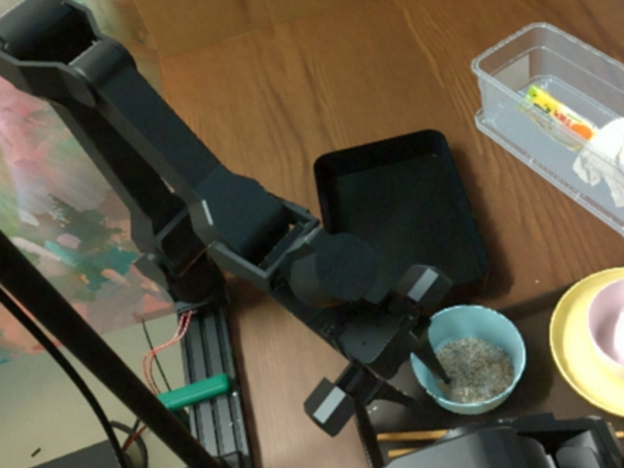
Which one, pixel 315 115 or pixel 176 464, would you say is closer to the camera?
pixel 315 115

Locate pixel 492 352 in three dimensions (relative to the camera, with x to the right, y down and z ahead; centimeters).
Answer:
(19.9, 13.1, 78.5)

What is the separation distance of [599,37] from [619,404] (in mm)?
627

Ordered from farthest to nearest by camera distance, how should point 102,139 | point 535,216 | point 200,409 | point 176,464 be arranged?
point 176,464
point 535,216
point 200,409
point 102,139

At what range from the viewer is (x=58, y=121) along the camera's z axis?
1.436m

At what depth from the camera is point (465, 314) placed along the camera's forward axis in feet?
2.590

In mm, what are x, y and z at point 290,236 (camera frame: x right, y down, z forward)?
(-19, 2, 641)

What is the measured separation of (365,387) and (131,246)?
1.147 metres

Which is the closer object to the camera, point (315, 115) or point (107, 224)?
point (315, 115)

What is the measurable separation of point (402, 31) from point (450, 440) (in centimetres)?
104.3

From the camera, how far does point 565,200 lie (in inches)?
35.94

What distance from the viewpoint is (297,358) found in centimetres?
85.6

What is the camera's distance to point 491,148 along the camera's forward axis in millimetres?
1002

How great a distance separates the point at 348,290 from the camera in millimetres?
588

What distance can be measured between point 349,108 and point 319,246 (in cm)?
57.7

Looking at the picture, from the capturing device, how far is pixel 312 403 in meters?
0.688

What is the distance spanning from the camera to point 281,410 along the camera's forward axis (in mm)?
816

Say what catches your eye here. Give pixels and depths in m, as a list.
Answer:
- clear plastic bin [546,47]: 0.999 m
- light blue bowl [477,322]: 0.793 m
